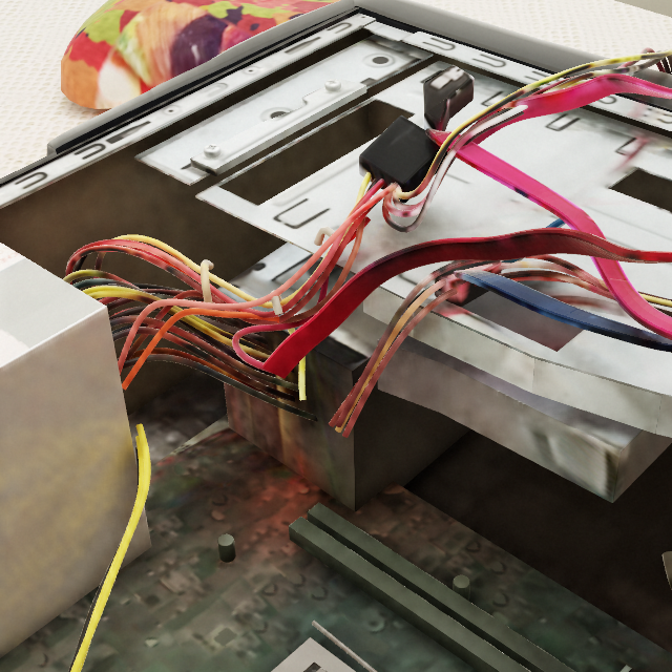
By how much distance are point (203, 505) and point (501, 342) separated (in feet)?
0.512

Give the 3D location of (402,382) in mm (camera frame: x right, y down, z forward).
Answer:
(22, 15, 400)

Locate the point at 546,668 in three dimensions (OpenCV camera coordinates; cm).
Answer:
(6.7, 10.6, 38.9)

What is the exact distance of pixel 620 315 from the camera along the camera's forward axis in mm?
364

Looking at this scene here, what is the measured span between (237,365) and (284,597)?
83mm

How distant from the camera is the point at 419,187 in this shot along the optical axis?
38.1 centimetres

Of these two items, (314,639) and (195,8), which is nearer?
(314,639)

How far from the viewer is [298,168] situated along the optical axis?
20.94 inches

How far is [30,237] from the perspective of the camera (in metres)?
0.436

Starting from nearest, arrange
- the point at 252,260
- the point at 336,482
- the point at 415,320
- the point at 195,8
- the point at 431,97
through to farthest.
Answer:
the point at 415,320
the point at 431,97
the point at 336,482
the point at 252,260
the point at 195,8

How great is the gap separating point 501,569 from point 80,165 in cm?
20.7

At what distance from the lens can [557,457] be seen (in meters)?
0.370

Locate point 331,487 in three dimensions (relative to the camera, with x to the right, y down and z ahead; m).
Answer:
(-0.002, 0.057, 0.460)

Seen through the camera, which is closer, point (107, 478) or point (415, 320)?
point (415, 320)

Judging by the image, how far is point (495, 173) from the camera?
0.370 m

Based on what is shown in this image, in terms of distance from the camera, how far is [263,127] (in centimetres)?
45.6

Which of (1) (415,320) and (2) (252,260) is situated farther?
(2) (252,260)

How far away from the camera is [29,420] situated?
37.3 centimetres

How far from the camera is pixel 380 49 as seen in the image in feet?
1.676

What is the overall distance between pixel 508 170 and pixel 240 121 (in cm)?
13.6

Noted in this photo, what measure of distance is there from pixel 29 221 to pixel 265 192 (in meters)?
0.121

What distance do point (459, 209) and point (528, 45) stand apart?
0.112 m

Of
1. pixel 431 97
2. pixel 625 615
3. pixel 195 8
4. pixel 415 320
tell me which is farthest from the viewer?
pixel 195 8
